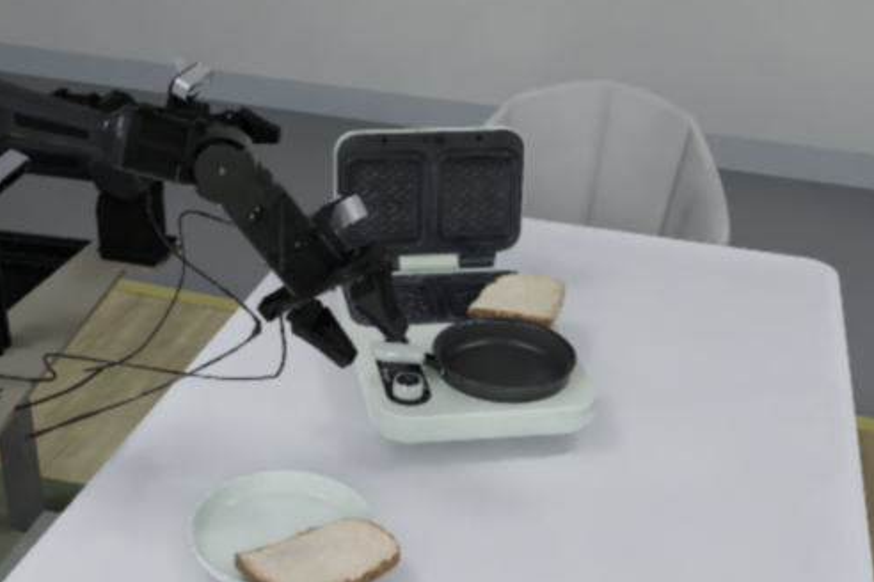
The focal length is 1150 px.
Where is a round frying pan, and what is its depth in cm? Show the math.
Location: (519, 357)
Edges: (382, 360), (575, 360)
Span in pixels = 575 − 382 = 193 px
Physical span ≈ 22.6 cm
Depth = focal length × physical span / span in pixels = 1150 × 22.6 / 193 = 134.7 cm
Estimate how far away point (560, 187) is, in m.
1.980
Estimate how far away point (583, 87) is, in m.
1.956
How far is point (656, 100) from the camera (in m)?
1.911
